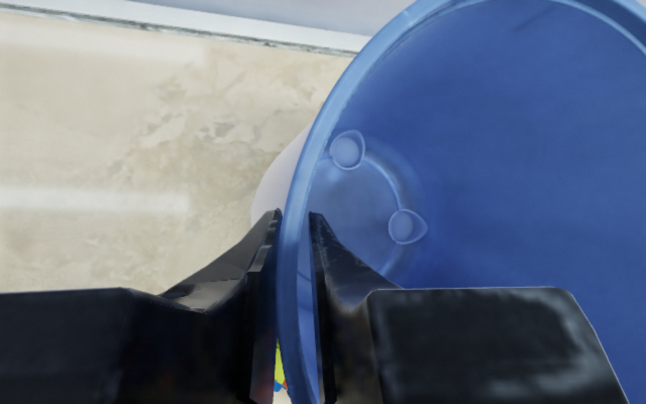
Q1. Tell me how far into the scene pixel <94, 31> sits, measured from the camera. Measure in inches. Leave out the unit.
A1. 14.4

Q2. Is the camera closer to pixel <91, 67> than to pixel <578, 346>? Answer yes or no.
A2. no

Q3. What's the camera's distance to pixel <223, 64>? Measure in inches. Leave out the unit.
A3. 15.6

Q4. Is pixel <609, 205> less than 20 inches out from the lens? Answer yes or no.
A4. yes

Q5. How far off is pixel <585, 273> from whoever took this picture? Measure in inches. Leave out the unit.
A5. 10.1

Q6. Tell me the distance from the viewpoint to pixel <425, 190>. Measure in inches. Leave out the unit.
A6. 16.3

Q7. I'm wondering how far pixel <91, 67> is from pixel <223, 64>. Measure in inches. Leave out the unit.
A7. 5.0

